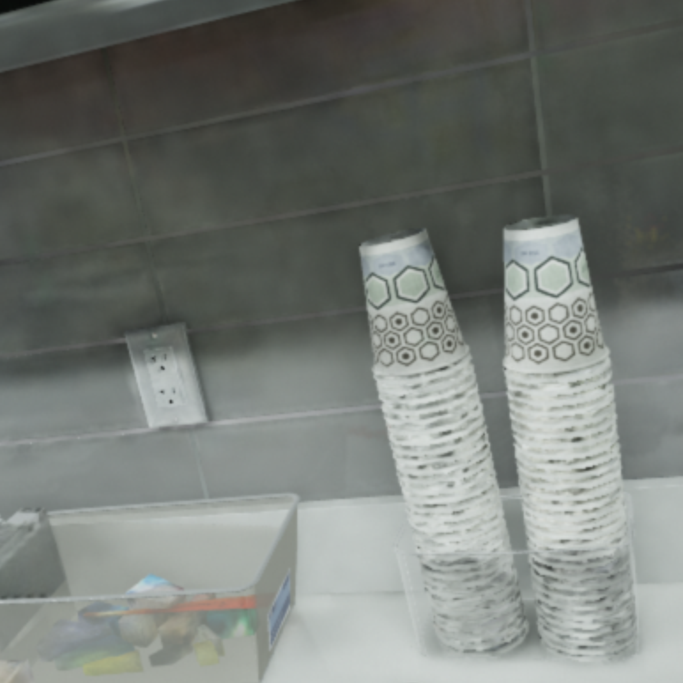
(1) From where this photo was taken, how far away is the translucent plastic bin located at (76,623)?
Solution: approximately 878 millimetres
(2) For this image, determine the depth of pixel (653,377).
Solution: approximately 899 millimetres
(3) How far is pixel (234,43) from where the picture was taken?
Solution: approximately 898 millimetres
(4) From the camera's point of view, which is nearer: pixel (46,292) or pixel (377,269)?
Solution: pixel (377,269)
